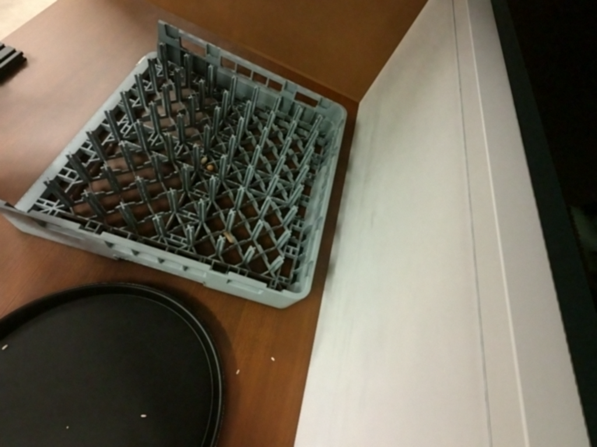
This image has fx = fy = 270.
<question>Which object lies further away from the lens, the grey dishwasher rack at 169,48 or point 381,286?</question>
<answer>the grey dishwasher rack at 169,48</answer>
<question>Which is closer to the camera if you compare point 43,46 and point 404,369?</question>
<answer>point 404,369</answer>
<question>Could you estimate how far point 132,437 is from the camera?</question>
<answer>0.384 m</answer>
